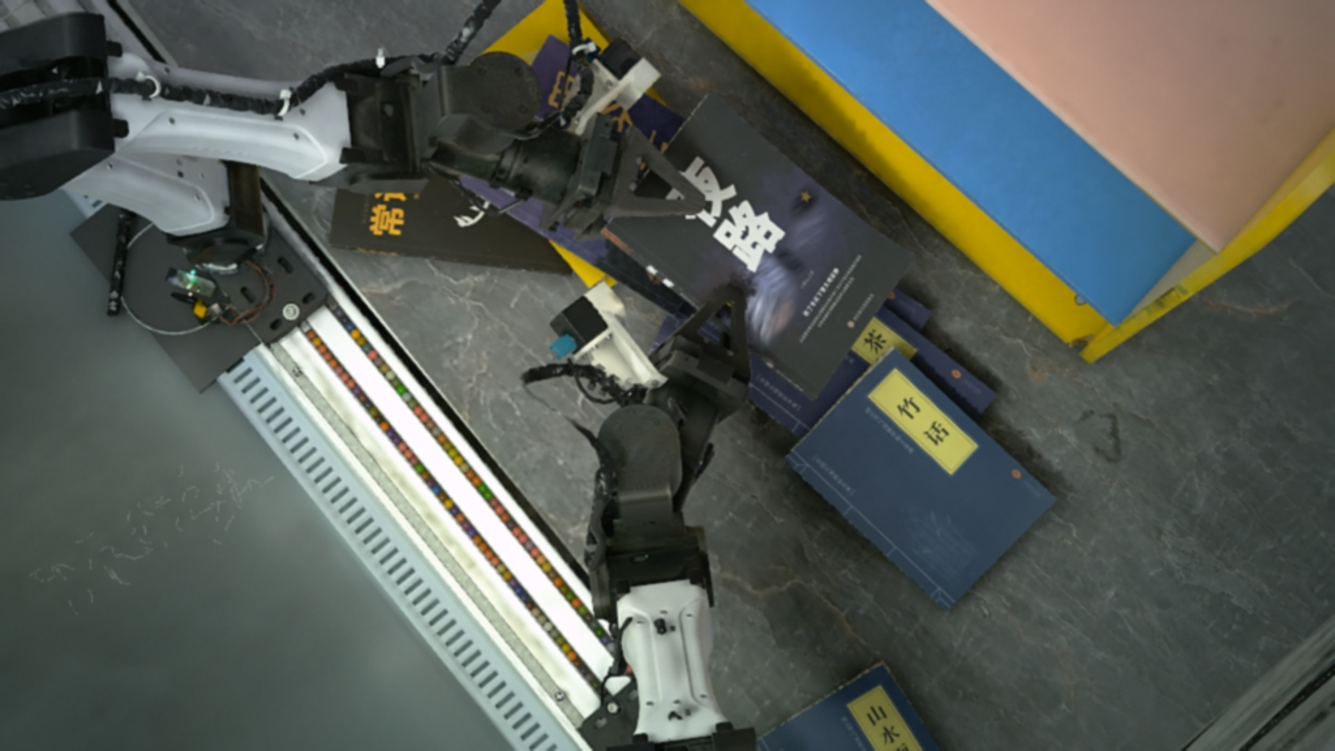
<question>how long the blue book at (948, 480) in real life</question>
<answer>18 centimeters</answer>
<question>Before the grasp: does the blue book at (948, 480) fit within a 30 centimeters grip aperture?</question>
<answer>yep</answer>
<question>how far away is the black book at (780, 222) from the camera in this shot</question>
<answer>140 centimeters</answer>
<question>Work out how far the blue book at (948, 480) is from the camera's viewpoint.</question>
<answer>146 centimeters</answer>
